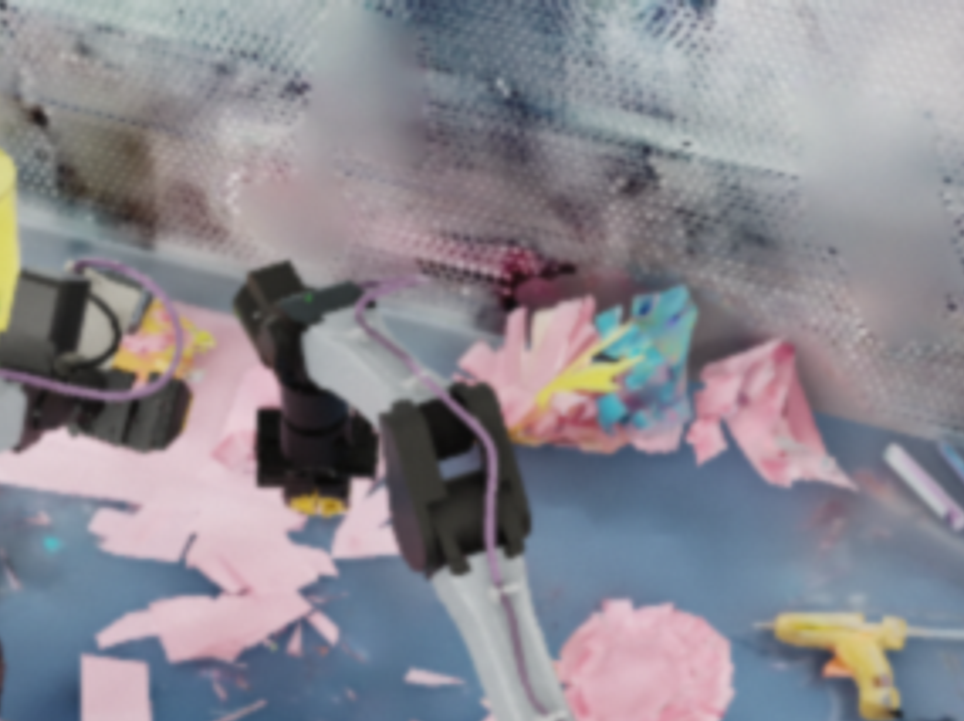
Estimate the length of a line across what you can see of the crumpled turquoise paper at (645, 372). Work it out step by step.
Physical span ≈ 13.1 cm
Edges: (642, 450), (648, 295)
Apparent span = √((648 - 642)² + (450 - 295)²) = 155 px
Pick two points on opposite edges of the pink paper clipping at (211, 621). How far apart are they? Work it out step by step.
Physical span ≈ 12.3 cm
Edges: (159, 633), (304, 602)
Apparent span = √((304 - 159)² + (633 - 602)²) = 148 px
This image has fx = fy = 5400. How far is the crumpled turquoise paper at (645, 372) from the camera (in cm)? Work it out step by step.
Distance from the camera = focal length · physical span / apparent span = 5400 · 13.1 / 155 = 456.4 cm
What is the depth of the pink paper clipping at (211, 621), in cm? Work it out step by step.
Distance from the camera = focal length · physical span / apparent span = 5400 · 12.3 / 148 = 448.8 cm
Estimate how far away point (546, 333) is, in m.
4.561
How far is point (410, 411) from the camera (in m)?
4.085
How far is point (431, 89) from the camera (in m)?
4.557
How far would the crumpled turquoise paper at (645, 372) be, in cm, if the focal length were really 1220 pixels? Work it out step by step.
Distance from the camera = focal length · physical span / apparent span = 1220 · 13.1 / 155 = 103.1 cm
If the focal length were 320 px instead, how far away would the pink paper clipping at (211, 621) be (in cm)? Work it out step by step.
Distance from the camera = focal length · physical span / apparent span = 320 · 12.3 / 148 = 26.6 cm
